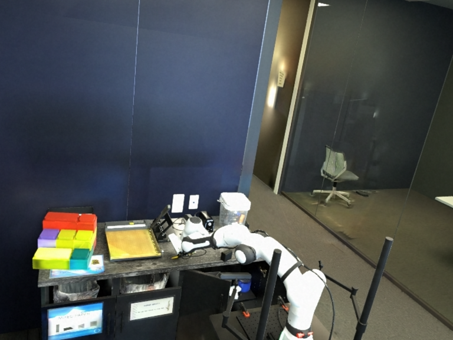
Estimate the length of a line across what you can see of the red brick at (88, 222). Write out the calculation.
Actual size: about 11.4 cm
Edge pixels: (77, 222), (96, 223)
Apparent size = sqrt((96 - 77)^2 + (223 - 222)^2) = 19 px
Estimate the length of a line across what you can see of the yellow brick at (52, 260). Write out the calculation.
Actual size: about 11.8 cm
Edge pixels: (52, 247), (52, 269)
Apparent size = 269 - 247 = 22 px
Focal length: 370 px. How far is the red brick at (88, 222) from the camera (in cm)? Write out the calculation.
Distance = focal length * actual size / apparent size = 370 * 11.4 / 19 = 222.0 cm
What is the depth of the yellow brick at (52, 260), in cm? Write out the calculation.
Distance = focal length * actual size / apparent size = 370 * 11.8 / 22 = 198.5 cm
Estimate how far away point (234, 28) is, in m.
2.52
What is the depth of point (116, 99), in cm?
238.5
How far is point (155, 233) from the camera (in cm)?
256.5
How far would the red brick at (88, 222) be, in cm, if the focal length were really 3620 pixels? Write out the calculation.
Distance = focal length * actual size / apparent size = 3620 * 11.4 / 19 = 2172.0 cm
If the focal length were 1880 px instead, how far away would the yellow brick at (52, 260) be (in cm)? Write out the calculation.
Distance = focal length * actual size / apparent size = 1880 * 11.8 / 22 = 1008.4 cm
